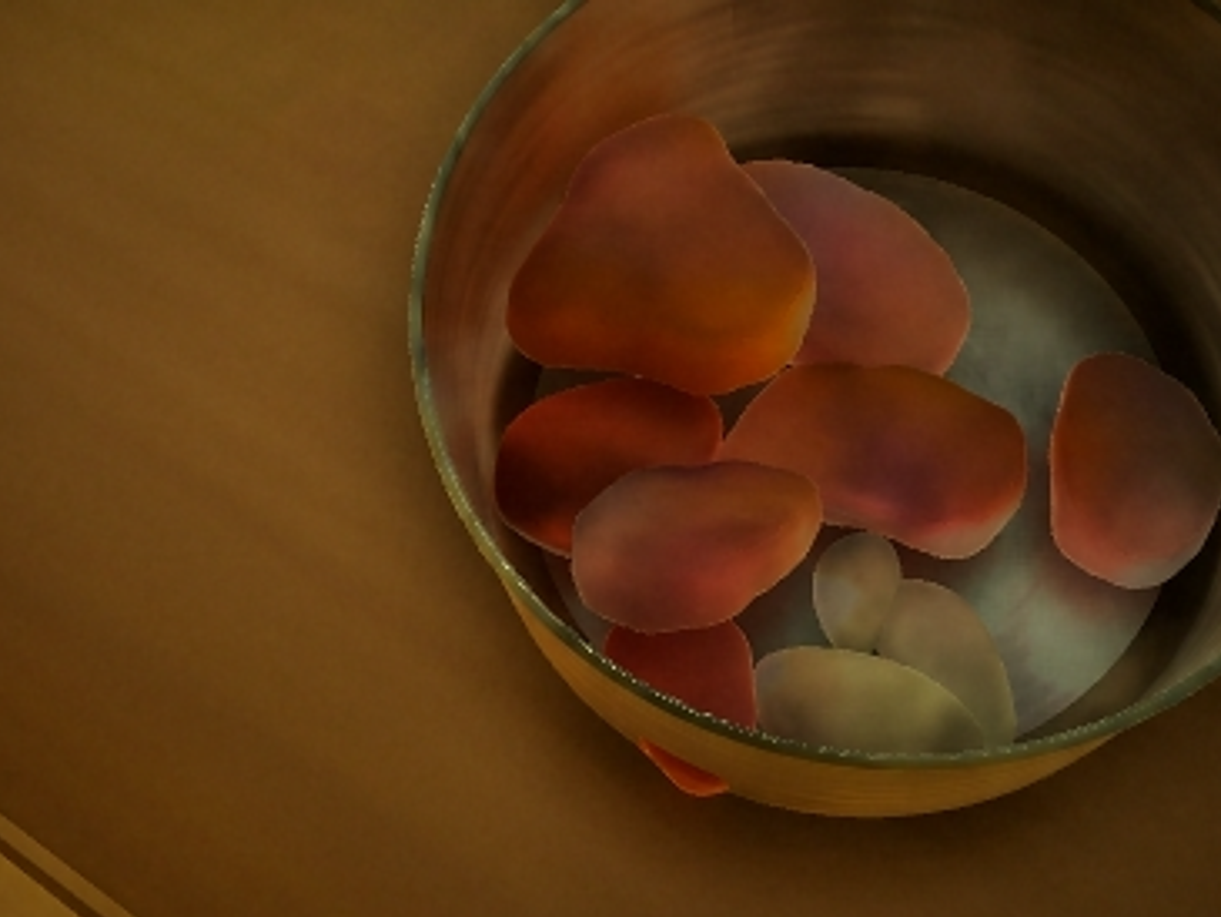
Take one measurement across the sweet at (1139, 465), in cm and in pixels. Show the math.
True size: about 2.0 cm
Edge pixels: (1139, 358), (1139, 588)
Size in the image = 588 - 358 = 230 px
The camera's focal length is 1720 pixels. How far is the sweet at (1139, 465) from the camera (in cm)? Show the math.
Depth = focal length * true size / size in the image = 1720 * 2.0 / 230 = 15.0 cm
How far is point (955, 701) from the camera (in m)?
0.140
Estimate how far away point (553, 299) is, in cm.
14.6
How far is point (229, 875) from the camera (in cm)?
14.9
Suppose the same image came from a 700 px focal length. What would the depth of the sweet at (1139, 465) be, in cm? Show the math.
Depth = focal length * true size / size in the image = 700 * 2.0 / 230 = 6.1 cm
